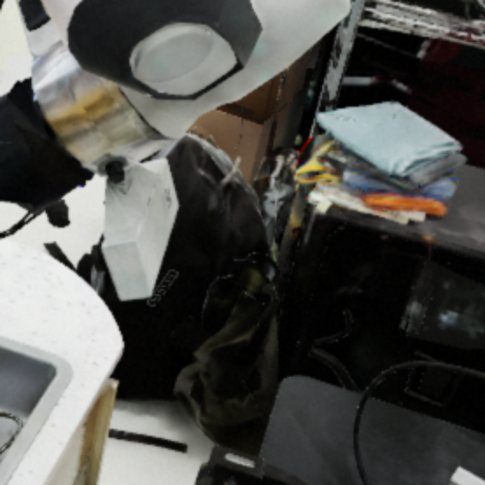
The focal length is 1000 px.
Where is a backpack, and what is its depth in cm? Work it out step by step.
Location: (247, 382)
Opposite edges: (180, 353), (278, 354)
Size in pixels = sqrt((278 - 180)**2 + (354 - 353)**2) = 98 px
True size ~ 16.1 cm
Distance = focal length * true size / size in pixels = 1000 * 16.1 / 98 = 164.3 cm
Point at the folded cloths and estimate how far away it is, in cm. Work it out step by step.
Location: (386, 181)
Opposite edges: (301, 149), (455, 171)
Size in pixels = sqrt((455 - 301)**2 + (171 - 149)**2) = 156 px
True size ~ 25.1 cm
Distance = focal length * true size / size in pixels = 1000 * 25.1 / 156 = 160.9 cm
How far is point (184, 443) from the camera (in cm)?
169.3
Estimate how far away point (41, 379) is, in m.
0.95
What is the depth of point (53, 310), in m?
1.02
